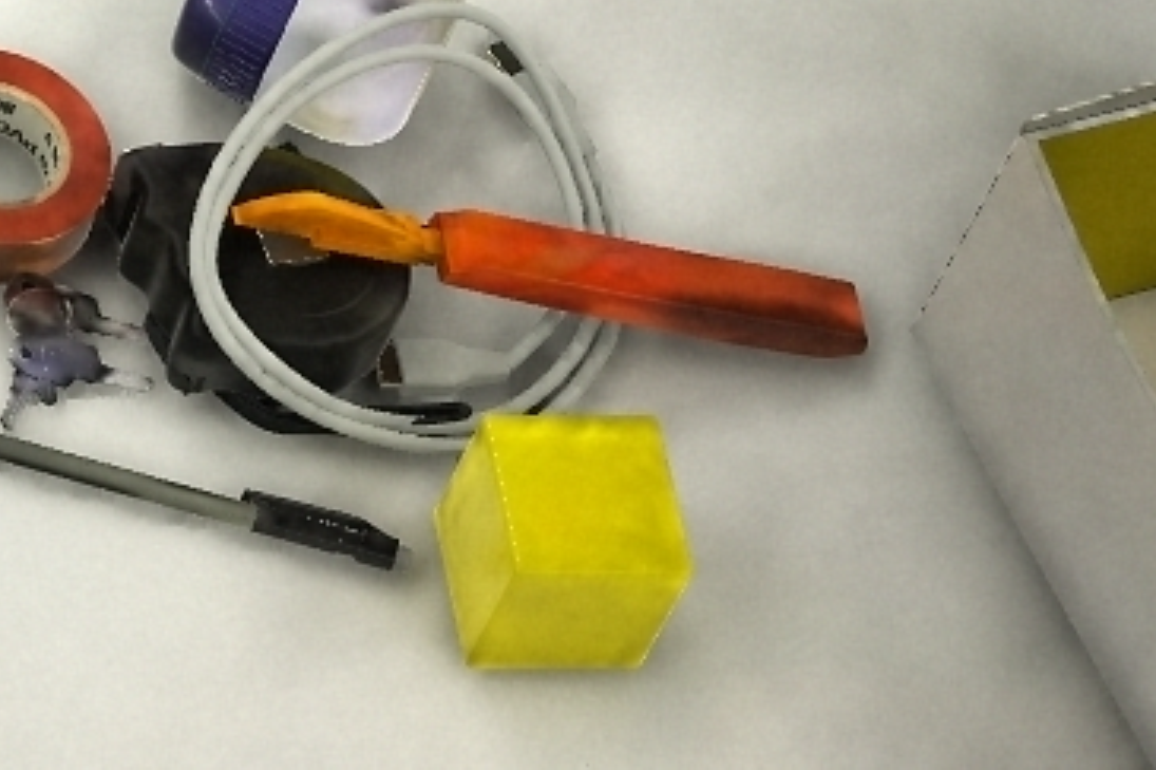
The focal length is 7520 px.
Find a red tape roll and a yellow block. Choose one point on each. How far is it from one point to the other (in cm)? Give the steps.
Red tape roll: at (7, 248), depth ≈ 202.2 cm
Yellow block: at (587, 565), depth ≈ 196.4 cm
Gap in the image plane ≈ 17.1 cm
Depth gap = 202.2 - 196.4 = 5.8 cm
Total distance = sqrt(gap in the image plane^2 + depth gap^2) = sqrt(17.1^2 + 5.8^2) = 18.1 cm
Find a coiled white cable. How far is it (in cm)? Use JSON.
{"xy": [584, 191], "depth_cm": 209.0}
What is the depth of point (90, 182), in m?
2.040
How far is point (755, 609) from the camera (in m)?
2.030
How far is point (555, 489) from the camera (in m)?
1.977
